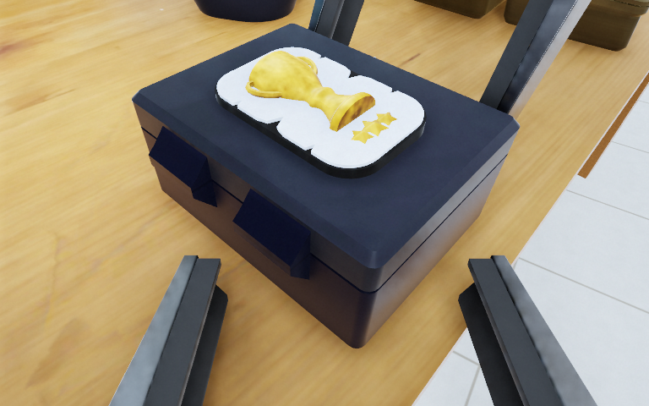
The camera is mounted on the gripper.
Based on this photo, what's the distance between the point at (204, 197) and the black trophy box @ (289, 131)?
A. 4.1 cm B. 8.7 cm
A. 4.1 cm
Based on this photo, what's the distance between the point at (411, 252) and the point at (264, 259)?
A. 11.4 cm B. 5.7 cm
B. 5.7 cm
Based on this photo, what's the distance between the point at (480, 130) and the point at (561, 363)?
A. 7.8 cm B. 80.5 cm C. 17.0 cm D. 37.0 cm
A. 7.8 cm
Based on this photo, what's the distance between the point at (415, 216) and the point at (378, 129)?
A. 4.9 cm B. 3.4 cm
B. 3.4 cm
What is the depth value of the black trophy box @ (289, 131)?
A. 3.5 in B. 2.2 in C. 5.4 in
C. 5.4 in
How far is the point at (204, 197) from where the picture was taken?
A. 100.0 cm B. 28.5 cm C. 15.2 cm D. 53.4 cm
C. 15.2 cm
